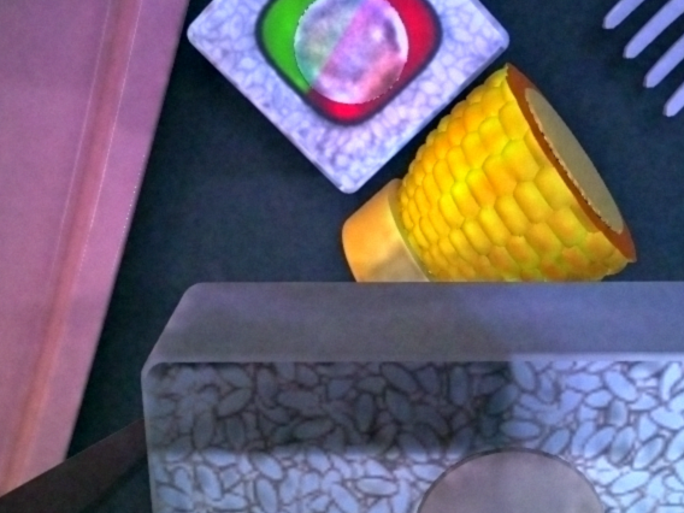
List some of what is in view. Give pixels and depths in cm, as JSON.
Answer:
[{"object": "white block", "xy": [288, 25], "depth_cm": 15.2}]

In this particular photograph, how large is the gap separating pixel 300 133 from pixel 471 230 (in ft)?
0.104

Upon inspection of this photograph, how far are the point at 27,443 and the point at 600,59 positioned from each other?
5.06 inches

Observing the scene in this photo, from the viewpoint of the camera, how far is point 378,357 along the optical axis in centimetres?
9.1

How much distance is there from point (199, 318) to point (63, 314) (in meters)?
0.087

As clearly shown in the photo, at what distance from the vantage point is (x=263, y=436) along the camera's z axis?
9.4 cm

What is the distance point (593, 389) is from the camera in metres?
0.091

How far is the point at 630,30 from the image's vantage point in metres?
0.171

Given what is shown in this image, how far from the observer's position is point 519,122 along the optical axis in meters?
0.144

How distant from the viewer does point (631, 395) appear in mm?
91

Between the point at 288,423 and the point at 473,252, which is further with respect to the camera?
the point at 473,252

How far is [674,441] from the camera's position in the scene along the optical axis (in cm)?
9.2

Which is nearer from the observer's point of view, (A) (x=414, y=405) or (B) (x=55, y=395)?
(A) (x=414, y=405)

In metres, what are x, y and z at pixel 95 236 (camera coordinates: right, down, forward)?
(-0.043, -0.003, 0.174)

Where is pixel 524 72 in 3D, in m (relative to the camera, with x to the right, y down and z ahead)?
(0.033, -0.033, 0.174)

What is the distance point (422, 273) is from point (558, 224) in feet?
0.079

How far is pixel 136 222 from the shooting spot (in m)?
0.186

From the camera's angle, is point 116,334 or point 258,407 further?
point 116,334
